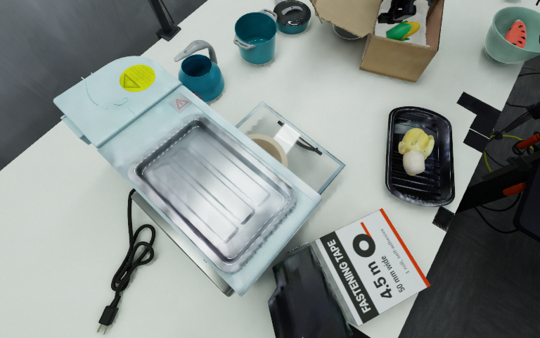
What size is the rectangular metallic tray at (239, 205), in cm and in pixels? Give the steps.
Real span ≈ 22.8 cm
Edge pixels: (163, 136), (266, 239)
Apparent span = √((266 - 163)² + (239 - 136)²) = 146 px
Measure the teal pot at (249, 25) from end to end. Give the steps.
Real span ≈ 13.5 cm
Edge pixels: (255, 12), (255, 64)
Apparent span = 64 - 12 = 52 px
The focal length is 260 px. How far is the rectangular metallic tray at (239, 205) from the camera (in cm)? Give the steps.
Distance from the camera = focal length · real span / apparent span = 260 · 22.8 / 146 = 40.6 cm
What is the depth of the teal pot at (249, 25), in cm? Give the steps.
Distance from the camera = focal length · real span / apparent span = 260 · 13.5 / 52 = 67.5 cm
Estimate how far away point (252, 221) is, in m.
0.38
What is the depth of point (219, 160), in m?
0.41
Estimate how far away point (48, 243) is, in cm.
55.4
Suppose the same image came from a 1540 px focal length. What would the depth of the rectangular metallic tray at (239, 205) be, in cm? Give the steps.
Distance from the camera = focal length · real span / apparent span = 1540 · 22.8 / 146 = 240.5 cm
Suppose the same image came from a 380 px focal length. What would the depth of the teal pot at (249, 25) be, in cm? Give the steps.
Distance from the camera = focal length · real span / apparent span = 380 · 13.5 / 52 = 98.7 cm
